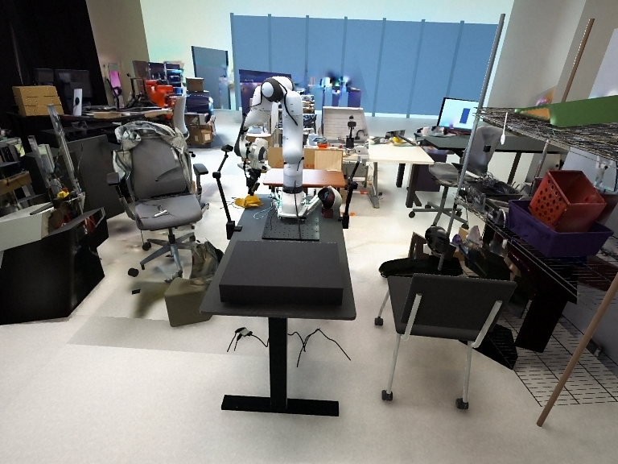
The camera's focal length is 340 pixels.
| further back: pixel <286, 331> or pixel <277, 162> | Pixel <277, 162> |
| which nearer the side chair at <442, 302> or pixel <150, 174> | The side chair at <442, 302> |
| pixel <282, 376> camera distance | 1.57 m |
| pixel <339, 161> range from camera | 2.74 m |
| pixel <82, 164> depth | 3.14 m |
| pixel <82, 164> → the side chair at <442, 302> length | 3.27 m |
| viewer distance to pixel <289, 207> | 1.92 m |
